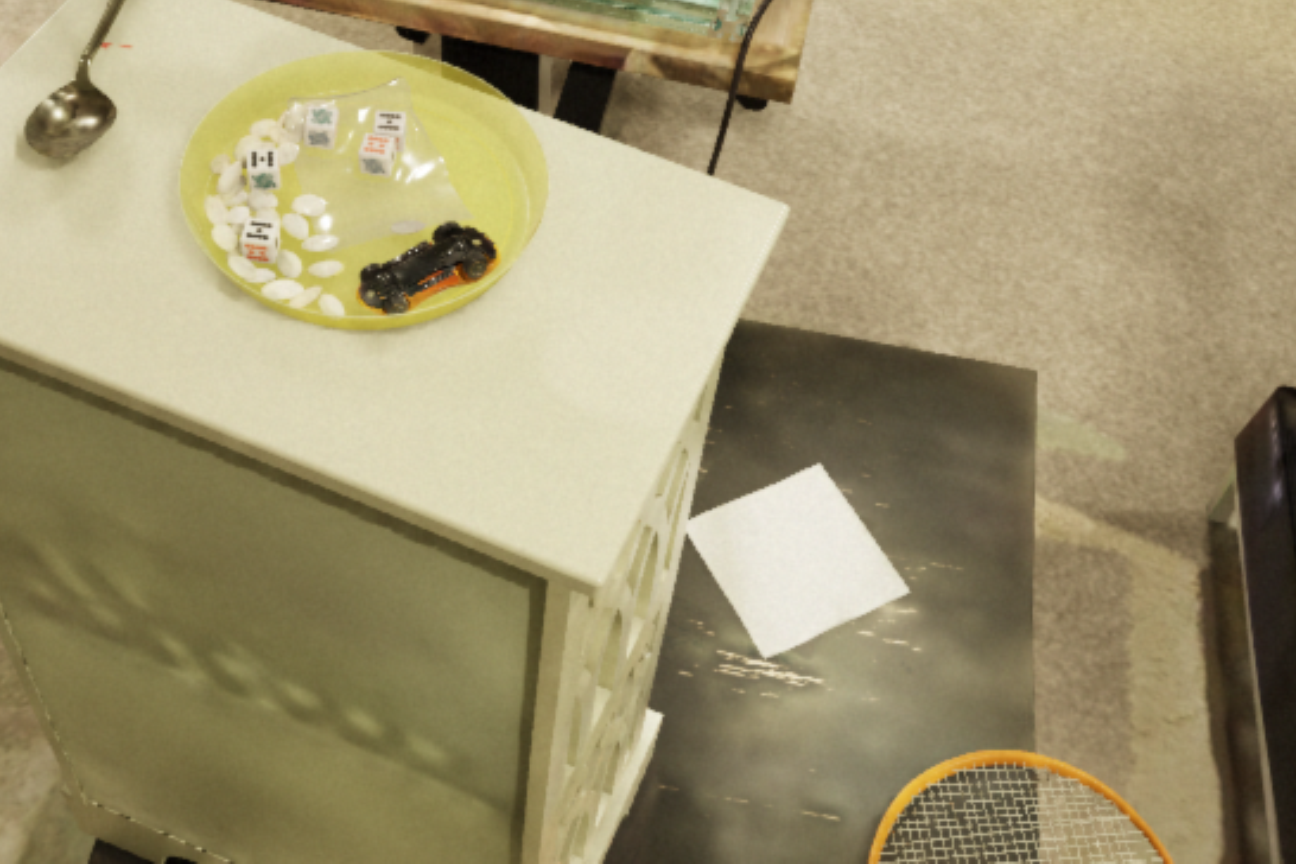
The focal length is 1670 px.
Query: Please compute the straight-line distance between the clear plastic wrapper at (366, 167) and the white paper napkin at (803, 542). Use mm. Digits only.
Result: 876
Query: Can the hand, opened 50mm, get around the clear plastic wrapper at (366, 167)? True or false?
Result: False
Query: What is the distance between the badminton racket at (950, 765) and the silver spoon at (58, 136), measured point to point in mm? Digits only.
Result: 981
Query: Where along the depth axis is the clear plastic wrapper at (366, 167), counting from the camera in mm? Digits only.
Result: 859
